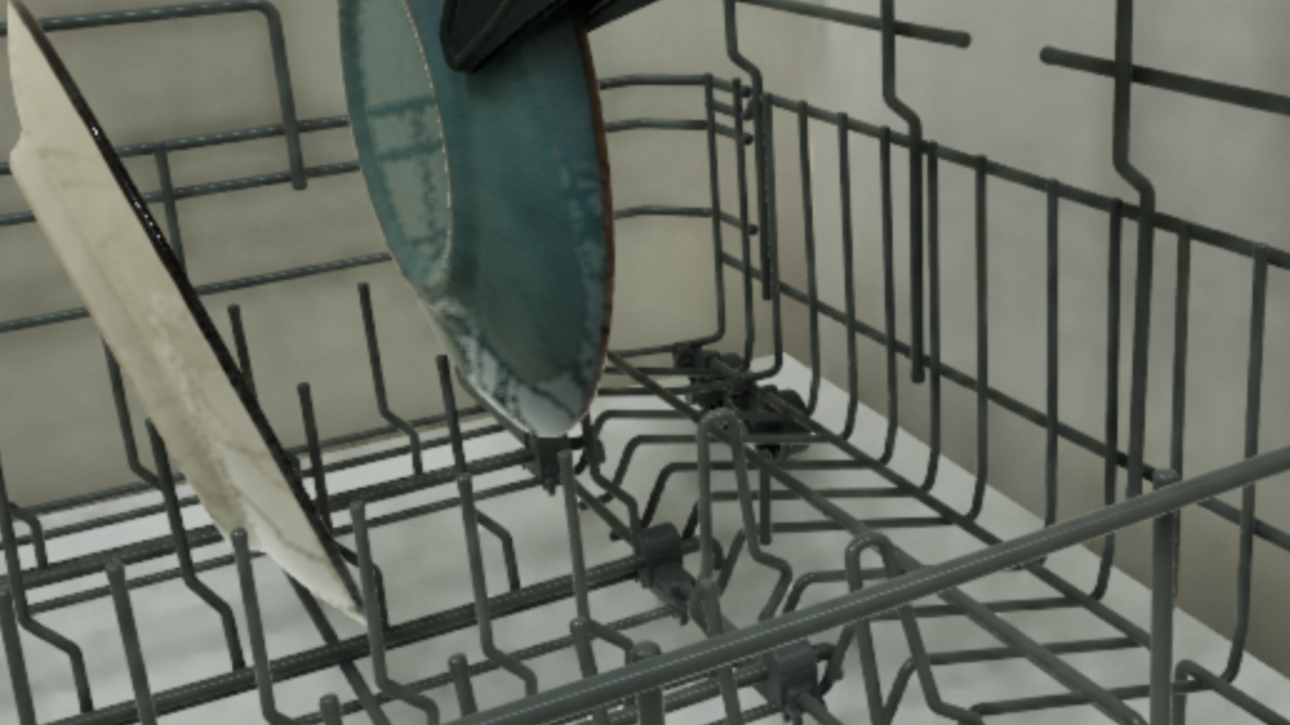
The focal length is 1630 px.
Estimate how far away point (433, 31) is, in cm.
45.4
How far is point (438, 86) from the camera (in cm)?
45.4
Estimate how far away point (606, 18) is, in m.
0.43
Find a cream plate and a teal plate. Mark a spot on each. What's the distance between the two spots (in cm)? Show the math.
Cream plate: at (148, 336), depth ~ 42.1 cm
Teal plate: at (448, 146), depth ~ 45.7 cm
Offset in the image plane ~ 8.8 cm
Depth offset = 45.7 - 42.1 = 3.6 cm
Total distance = sqrt(offset in the image plane**2 + depth offset**2) = sqrt(8.8**2 + 3.6**2) = 9.5 cm
